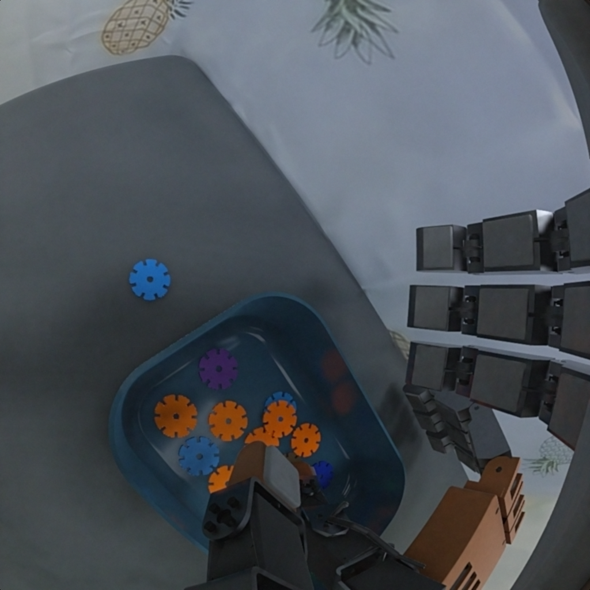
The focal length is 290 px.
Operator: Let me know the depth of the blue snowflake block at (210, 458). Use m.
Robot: The camera is 0.19 m from the blue snowflake block at (210, 458).
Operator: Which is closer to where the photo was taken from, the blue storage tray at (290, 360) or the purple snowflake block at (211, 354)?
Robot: the purple snowflake block
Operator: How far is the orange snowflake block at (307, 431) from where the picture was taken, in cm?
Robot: It's 24 cm away.
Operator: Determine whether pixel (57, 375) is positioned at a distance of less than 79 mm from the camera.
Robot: no
